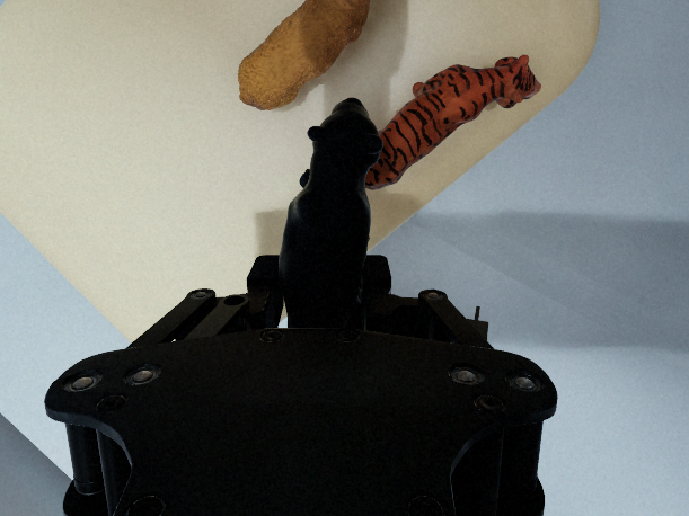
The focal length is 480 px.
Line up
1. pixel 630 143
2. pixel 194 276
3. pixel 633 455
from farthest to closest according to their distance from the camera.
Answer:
pixel 633 455 → pixel 630 143 → pixel 194 276

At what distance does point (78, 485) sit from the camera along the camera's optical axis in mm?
96

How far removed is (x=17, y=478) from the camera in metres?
0.417

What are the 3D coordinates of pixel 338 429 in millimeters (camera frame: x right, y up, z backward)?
(-1, -26, -80)

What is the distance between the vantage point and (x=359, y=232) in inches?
5.54

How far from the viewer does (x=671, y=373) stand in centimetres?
37.7

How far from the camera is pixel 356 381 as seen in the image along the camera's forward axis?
0.091 metres

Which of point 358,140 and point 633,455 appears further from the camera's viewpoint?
point 633,455

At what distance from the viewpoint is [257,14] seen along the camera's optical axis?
23.0 centimetres

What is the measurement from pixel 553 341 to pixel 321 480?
342mm

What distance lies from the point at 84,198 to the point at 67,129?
0.039 m

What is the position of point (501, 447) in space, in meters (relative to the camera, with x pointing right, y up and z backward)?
(0.027, -0.031, -0.087)

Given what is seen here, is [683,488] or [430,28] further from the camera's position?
[683,488]

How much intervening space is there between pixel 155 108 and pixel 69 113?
4.7 centimetres

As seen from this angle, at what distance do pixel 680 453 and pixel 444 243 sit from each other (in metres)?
0.252

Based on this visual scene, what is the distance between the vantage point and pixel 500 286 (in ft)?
1.182

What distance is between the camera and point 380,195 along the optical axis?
259 millimetres
